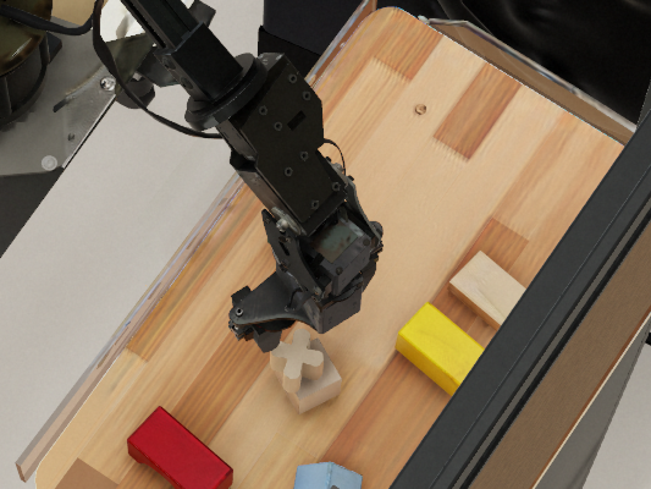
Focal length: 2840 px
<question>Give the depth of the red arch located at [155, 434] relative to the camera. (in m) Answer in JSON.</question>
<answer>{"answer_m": 1.69}</answer>
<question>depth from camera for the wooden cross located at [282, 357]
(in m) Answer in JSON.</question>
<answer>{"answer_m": 1.69}</answer>
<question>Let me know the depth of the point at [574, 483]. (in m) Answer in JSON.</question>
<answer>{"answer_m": 2.12}</answer>
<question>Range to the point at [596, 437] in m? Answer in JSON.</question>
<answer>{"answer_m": 2.04}</answer>
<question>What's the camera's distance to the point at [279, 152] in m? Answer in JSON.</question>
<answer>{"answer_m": 1.48}</answer>
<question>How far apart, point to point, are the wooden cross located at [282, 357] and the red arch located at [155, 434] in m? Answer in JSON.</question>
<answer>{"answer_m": 0.09}</answer>
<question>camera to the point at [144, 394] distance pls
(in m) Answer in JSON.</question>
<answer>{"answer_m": 1.74}</answer>
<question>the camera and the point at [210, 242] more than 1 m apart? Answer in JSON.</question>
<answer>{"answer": true}</answer>
